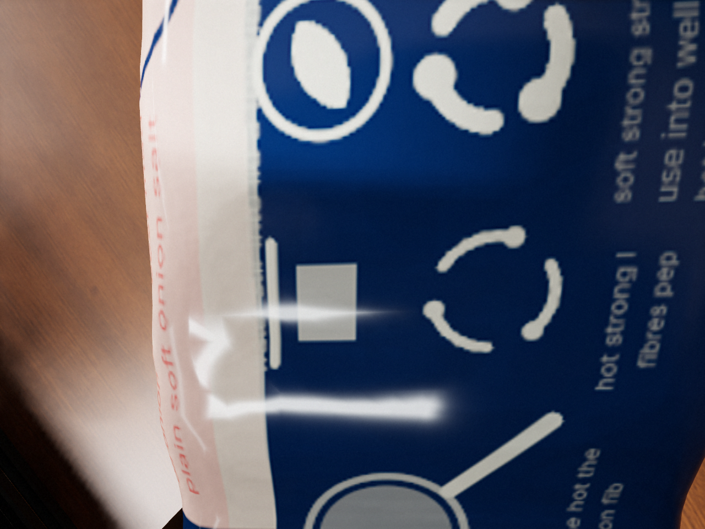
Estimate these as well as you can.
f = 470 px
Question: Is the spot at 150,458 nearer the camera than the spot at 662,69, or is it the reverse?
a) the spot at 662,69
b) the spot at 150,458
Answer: a

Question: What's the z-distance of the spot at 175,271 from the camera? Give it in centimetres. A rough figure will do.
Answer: 4 centimeters

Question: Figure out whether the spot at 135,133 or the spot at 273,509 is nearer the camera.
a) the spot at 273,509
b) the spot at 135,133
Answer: a

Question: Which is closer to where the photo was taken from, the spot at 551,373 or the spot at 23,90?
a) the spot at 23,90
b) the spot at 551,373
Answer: b

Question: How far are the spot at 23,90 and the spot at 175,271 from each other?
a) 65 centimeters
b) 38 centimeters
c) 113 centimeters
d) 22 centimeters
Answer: d

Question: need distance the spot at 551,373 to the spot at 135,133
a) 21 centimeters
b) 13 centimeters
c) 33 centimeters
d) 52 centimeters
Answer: a

